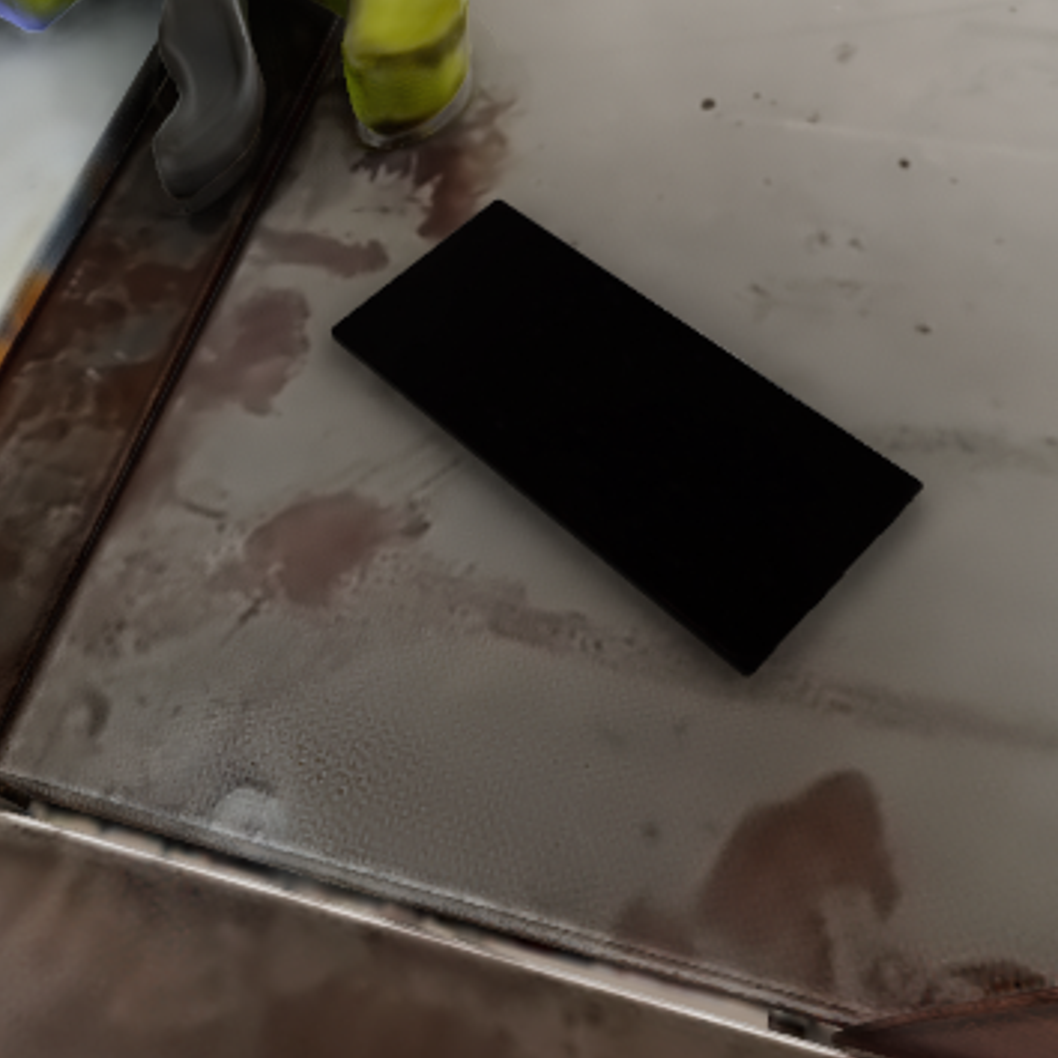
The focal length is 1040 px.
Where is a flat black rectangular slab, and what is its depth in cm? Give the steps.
Location: (727, 473)
Endpoints: (430, 248), (836, 582)
Apparent size = √((836 - 430)² + (582 - 248)²) = 526 px
Real size ≈ 10.9 cm
Distance from the camera = focal length · real size / apparent size = 1040 · 10.9 / 526 = 21.6 cm
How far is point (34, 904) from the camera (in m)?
0.169
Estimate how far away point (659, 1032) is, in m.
0.154
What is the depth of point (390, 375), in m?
0.213
